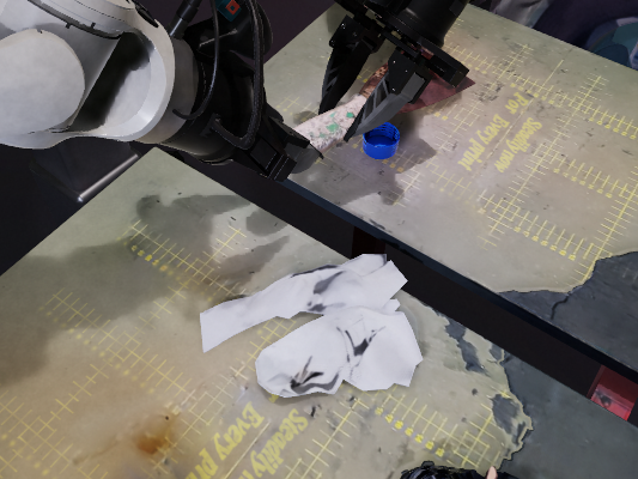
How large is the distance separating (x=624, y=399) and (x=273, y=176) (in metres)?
0.407

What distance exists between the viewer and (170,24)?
0.431 meters

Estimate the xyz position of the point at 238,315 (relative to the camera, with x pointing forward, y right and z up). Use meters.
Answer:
(0.626, -0.074, -0.070)

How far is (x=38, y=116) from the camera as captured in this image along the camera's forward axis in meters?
0.349

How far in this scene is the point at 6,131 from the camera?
0.347 metres

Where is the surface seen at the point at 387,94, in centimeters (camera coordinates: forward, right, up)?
(58.3, 5.9, 12.5)

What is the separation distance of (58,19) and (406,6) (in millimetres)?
306

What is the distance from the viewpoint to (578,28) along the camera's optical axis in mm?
1711

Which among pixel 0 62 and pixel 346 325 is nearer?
pixel 0 62

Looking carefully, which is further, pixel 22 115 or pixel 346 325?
pixel 346 325

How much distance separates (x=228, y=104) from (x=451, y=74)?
20.0 centimetres

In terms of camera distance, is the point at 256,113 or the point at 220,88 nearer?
the point at 256,113

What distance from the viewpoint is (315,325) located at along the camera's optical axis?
621 mm

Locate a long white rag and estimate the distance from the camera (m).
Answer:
(317,287), 0.645 m

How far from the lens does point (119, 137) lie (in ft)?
1.392

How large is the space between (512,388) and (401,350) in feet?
0.334

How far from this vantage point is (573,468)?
552 mm

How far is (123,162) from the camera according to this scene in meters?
0.949
